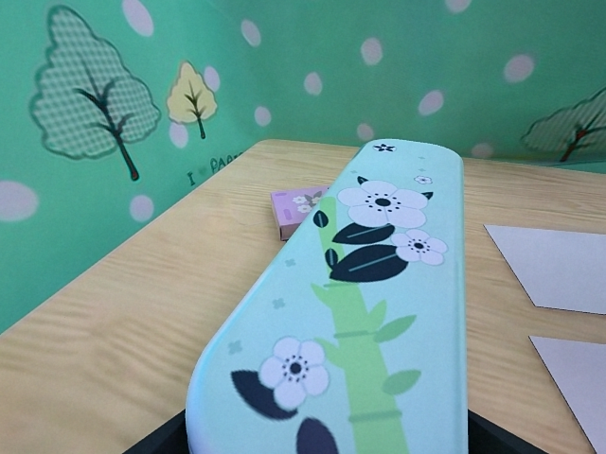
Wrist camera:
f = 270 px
Input: What is the distance between the camera and the white card at (574,267) (cm)? No need to be exact. Write numbers in words.
Output: Nineteen centimetres.
Input: How far does the point at (326,247) lie from the point of view of this shot (cm)? No need to be exact. Write numbers in words.
Output: Eleven centimetres.
Input: How far from the white card at (574,267) is the point at (288,364) (cm)? No need to be exact. Write numbers in words.
Output: Twenty-four centimetres.
Input: the depth at the point at (391,357) (cm)? No need to be exact. Write numbers in words.
Output: Seven centimetres.
